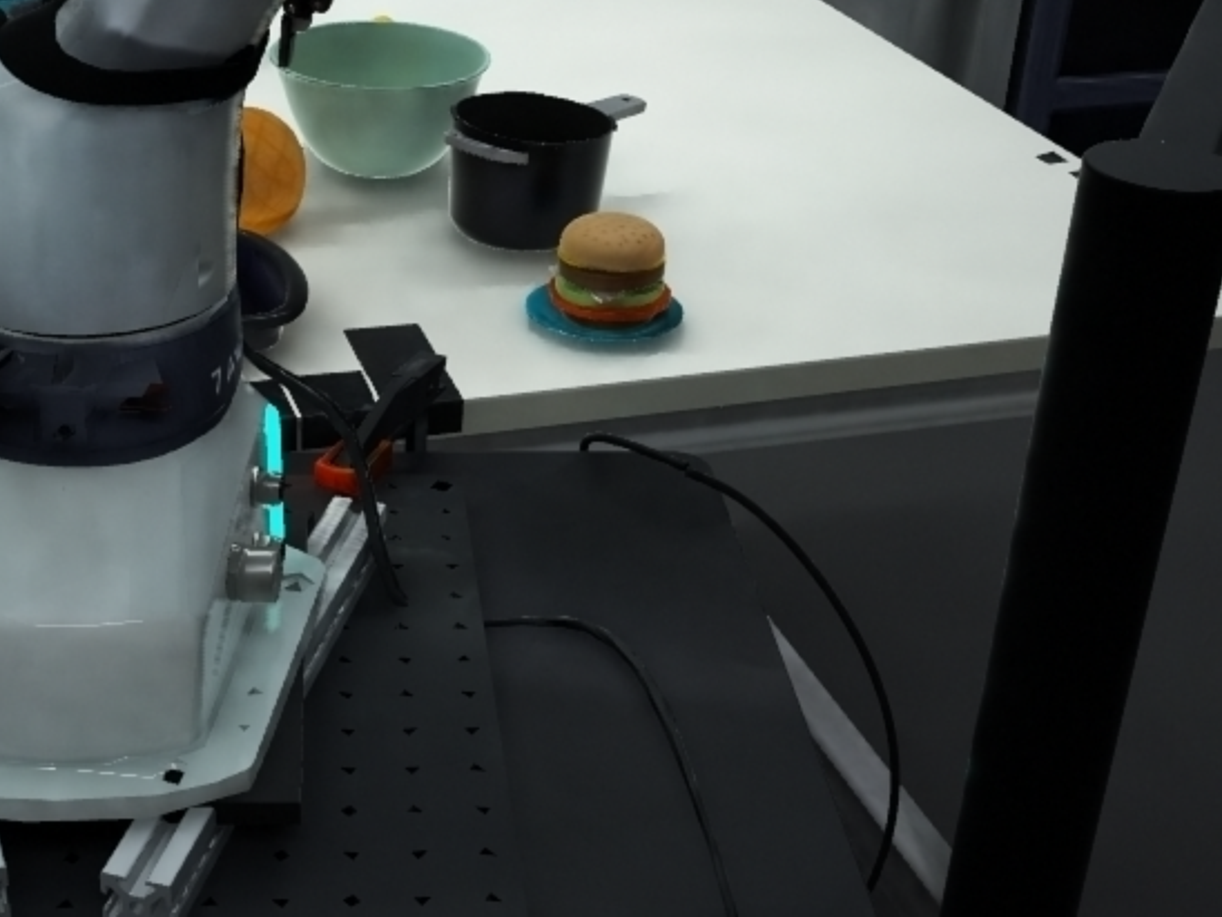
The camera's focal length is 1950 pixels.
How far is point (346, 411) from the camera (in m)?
1.150
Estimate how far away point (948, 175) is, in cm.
153.9
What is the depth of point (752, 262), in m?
1.370
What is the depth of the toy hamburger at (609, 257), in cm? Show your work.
Real size ~ 7.6 cm
Endpoints: (609, 211), (609, 330)
Apparent size = 330 - 211 = 119 px
Distance = focal length * real size / apparent size = 1950 * 7.6 / 119 = 124.5 cm
